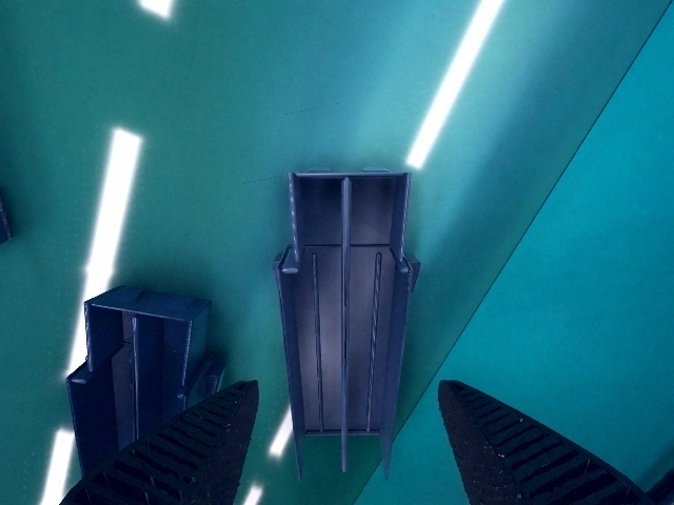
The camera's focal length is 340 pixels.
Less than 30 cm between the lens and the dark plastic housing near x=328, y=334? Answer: yep
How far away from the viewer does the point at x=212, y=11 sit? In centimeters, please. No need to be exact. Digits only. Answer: 11
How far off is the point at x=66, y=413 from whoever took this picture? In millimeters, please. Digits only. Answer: 171
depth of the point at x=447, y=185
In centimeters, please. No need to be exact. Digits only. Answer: 13
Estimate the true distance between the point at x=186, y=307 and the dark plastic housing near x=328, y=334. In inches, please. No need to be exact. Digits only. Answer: 2
